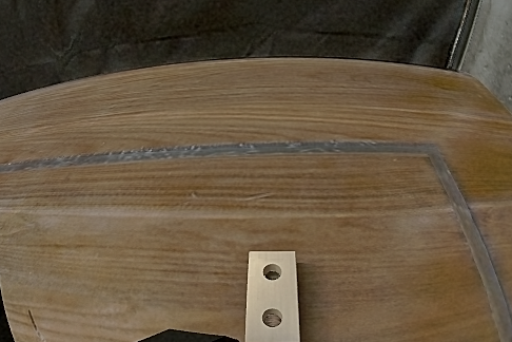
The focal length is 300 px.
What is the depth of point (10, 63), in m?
0.430
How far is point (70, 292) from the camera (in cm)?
18.6
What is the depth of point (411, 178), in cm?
27.8
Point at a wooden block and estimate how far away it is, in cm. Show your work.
Position in the image: (277, 292)
Endpoints: (246, 302), (297, 302)
Size in pixels = 297 - 246 = 51 px
Real size ≈ 3.0 cm
Depth = focal length · real size / size in pixels = 300 · 3.0 / 51 = 17.6 cm
